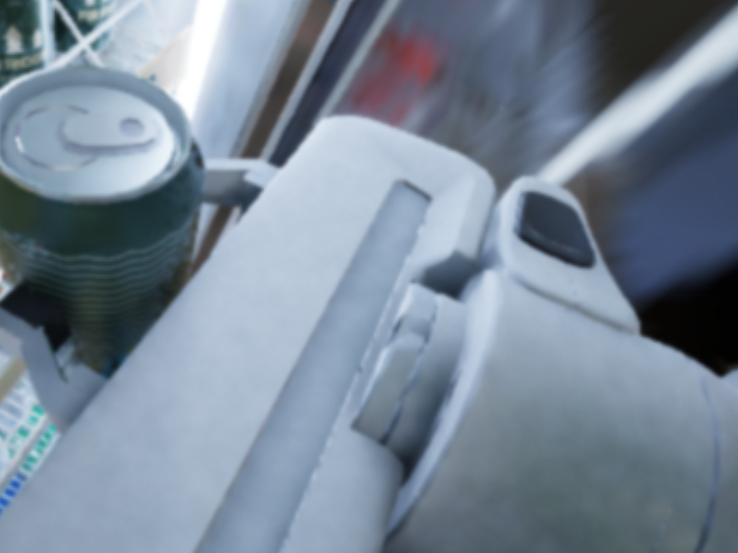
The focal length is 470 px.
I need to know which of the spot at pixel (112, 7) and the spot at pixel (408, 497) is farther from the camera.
The spot at pixel (112, 7)
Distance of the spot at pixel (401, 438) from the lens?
11.8 cm
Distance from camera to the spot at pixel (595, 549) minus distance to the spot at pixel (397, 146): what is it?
-8.4 cm
